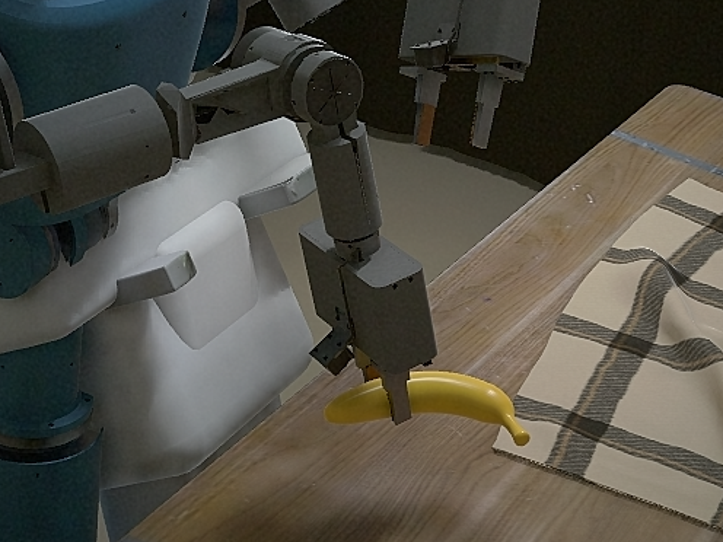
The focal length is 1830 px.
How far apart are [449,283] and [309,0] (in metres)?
0.36

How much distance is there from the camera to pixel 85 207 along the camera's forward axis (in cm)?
174.3

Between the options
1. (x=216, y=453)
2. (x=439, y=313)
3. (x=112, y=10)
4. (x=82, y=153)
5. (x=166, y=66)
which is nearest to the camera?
(x=82, y=153)

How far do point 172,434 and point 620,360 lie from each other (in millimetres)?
488

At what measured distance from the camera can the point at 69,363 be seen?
6.282 ft

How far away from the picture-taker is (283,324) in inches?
84.24

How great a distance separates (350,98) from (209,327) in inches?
26.04

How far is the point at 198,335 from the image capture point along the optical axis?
79.01 inches

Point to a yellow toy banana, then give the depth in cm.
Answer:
(494, 402), 153.8 cm

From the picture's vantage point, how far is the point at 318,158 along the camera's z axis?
1.42 meters

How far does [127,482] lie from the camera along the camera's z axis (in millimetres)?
2031

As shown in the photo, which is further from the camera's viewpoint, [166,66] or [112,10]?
[166,66]

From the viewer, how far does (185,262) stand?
189.7cm

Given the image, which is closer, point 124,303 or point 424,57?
point 424,57

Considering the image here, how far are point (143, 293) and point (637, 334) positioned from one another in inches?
20.13

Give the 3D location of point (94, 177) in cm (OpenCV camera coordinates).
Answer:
(-19.0, -6.7, 130.4)

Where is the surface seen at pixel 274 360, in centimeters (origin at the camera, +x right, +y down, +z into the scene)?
(-10.0, 10.3, 211.2)

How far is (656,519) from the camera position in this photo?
5.317 ft
